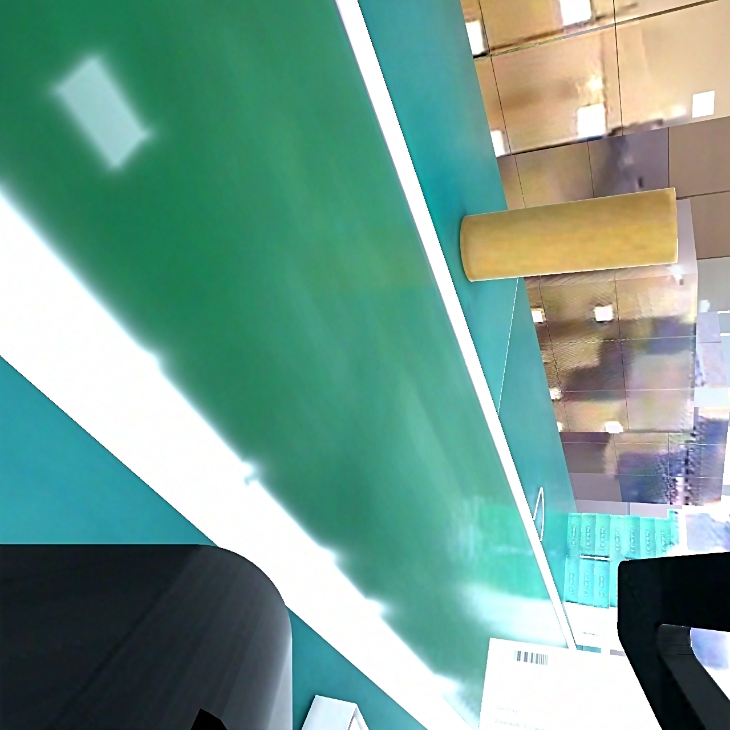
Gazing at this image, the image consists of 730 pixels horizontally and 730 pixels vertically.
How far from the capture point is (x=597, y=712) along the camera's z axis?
1.101 ft

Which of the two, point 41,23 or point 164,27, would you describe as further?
point 164,27

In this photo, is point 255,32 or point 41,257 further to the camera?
point 255,32

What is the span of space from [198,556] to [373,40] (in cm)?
63.7

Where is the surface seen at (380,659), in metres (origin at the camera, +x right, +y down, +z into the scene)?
(0.014, 0.262, 0.549)

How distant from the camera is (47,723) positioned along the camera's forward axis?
0.020 metres

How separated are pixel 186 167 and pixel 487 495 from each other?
71.1 cm

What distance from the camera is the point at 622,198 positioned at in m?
0.757

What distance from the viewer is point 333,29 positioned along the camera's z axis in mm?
517

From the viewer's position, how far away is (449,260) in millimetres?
783

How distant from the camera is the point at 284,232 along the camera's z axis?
0.434 m

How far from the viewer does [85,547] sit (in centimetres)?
3.8

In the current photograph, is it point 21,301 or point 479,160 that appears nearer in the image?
point 21,301

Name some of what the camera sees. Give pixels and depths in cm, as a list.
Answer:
- tan hollow cylinder (546, 242): 78.2 cm

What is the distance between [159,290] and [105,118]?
3.34 inches

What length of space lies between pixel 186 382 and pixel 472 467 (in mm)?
586

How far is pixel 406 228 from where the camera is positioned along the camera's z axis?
0.654 metres

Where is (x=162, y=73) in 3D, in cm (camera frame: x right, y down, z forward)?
(-10.8, -15.6, 33.0)
